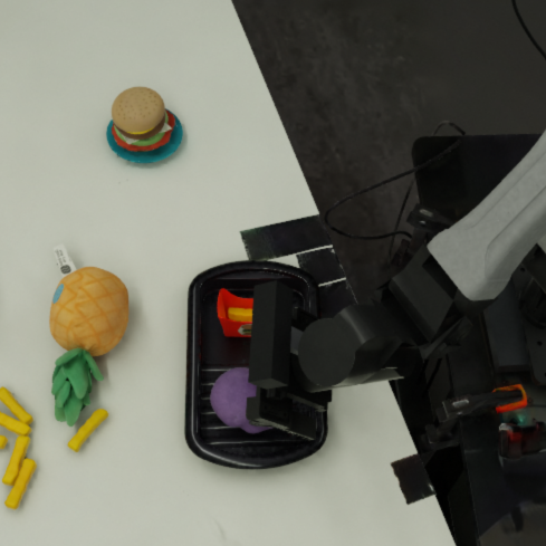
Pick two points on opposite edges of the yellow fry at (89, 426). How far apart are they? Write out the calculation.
True size ~ 5.3 cm
Opposite edges: (71, 449), (104, 409)
Apparent size = sqrt((104 - 71)**2 + (449 - 409)**2) = 52 px
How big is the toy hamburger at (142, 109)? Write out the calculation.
True size ~ 6.5 cm
Opposite edges: (111, 109), (164, 109)
Apparent size = 164 - 111 = 53 px
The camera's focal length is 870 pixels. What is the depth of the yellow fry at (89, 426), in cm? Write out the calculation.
Distance = focal length * true size / apparent size = 870 * 5.3 / 52 = 88.7 cm
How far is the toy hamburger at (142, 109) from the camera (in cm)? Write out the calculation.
Distance = focal length * true size / apparent size = 870 * 6.5 / 53 = 106.7 cm
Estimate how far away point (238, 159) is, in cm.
116.1
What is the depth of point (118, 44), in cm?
123.6
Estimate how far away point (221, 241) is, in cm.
109.4
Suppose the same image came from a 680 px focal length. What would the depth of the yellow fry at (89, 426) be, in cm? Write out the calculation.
Distance = focal length * true size / apparent size = 680 * 5.3 / 52 = 69.3 cm
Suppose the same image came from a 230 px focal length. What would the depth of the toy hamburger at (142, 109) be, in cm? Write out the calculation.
Distance = focal length * true size / apparent size = 230 * 6.5 / 53 = 28.2 cm
